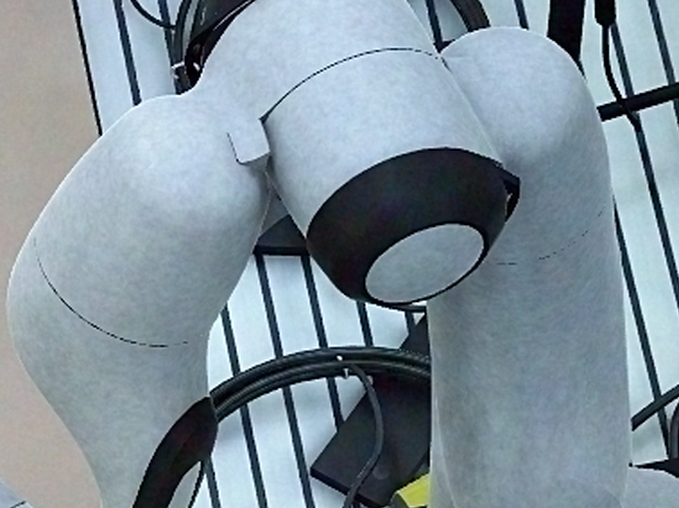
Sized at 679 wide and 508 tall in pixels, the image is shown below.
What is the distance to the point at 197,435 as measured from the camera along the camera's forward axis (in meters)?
3.34

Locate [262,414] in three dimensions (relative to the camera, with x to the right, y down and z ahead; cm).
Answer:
(-5.1, 10.7, 411.6)

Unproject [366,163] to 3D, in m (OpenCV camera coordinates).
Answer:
(0.014, -0.047, 3.209)

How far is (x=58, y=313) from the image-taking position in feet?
10.78

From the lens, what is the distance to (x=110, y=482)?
3349 mm

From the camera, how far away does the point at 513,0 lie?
4.29 metres

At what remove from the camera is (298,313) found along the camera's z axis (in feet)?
13.63

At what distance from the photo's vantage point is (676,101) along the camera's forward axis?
4255 mm

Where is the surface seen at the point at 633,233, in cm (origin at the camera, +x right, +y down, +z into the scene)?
(20.0, -1.4, 419.2)

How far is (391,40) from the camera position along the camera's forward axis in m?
3.25

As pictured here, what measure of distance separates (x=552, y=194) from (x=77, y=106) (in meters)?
0.79

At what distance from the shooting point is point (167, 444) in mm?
3331

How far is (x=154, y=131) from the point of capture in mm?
3239
